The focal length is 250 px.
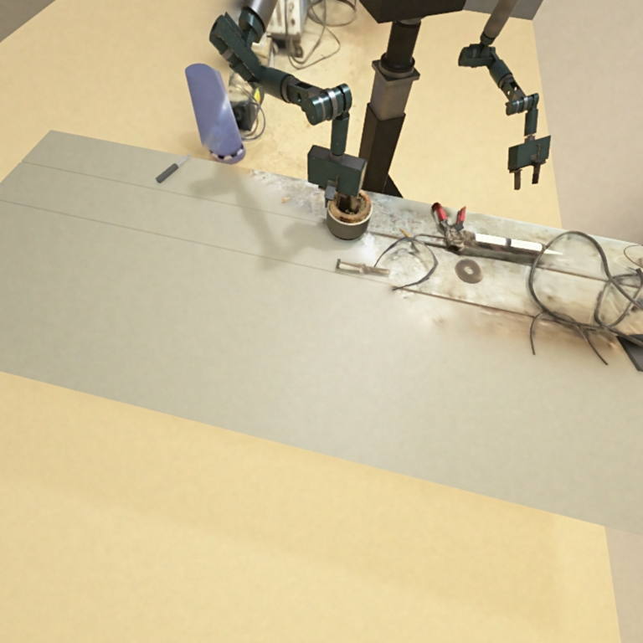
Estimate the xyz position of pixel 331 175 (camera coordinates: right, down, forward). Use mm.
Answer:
(28, -393, 681)

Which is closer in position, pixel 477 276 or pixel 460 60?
pixel 477 276

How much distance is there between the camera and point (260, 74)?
0.658 meters

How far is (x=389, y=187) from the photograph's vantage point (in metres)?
1.699

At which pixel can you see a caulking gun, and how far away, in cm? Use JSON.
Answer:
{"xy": [455, 237], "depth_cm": 81.5}

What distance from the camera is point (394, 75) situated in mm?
971

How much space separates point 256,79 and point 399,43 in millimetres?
615

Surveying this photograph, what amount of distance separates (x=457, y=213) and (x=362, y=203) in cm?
35.7

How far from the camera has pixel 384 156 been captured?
1.271 m

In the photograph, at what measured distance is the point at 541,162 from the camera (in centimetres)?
99.7

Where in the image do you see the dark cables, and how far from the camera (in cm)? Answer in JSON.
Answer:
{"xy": [636, 295], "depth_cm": 76.8}

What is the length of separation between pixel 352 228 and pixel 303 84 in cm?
35.1

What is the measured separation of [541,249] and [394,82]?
2.709 ft

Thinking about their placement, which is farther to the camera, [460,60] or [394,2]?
[460,60]

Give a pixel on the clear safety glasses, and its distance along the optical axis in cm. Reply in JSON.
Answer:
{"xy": [421, 250], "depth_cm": 80.6}

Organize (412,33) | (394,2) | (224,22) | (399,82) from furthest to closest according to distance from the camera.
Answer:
(399,82)
(412,33)
(394,2)
(224,22)

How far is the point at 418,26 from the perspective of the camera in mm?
870

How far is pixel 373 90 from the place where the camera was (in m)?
1.077

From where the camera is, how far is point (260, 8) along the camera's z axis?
0.605 metres

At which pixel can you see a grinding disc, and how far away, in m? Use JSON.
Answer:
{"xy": [477, 274], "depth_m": 0.808}

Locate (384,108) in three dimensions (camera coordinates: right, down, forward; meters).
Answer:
(0.266, -0.895, 1.066)
